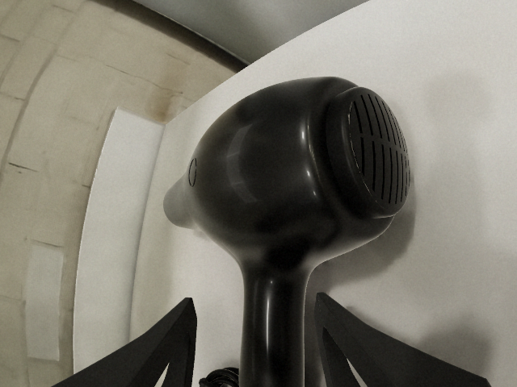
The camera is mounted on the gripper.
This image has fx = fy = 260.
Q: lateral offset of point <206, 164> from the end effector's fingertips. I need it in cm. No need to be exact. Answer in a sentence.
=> My estimate is 2 cm to the left.
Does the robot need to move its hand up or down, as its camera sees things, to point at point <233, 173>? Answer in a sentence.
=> Shift up, then it points at point <233, 173>.
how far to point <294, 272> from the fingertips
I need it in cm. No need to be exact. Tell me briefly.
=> Something like 2 cm.
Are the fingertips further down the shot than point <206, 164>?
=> Yes.
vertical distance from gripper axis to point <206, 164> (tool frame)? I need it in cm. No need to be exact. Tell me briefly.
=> About 5 cm up.
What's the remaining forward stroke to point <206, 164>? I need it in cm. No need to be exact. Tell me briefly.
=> 2 cm more.
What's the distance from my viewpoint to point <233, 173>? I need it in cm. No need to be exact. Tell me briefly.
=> 9 cm from the camera.
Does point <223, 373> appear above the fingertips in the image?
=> No.
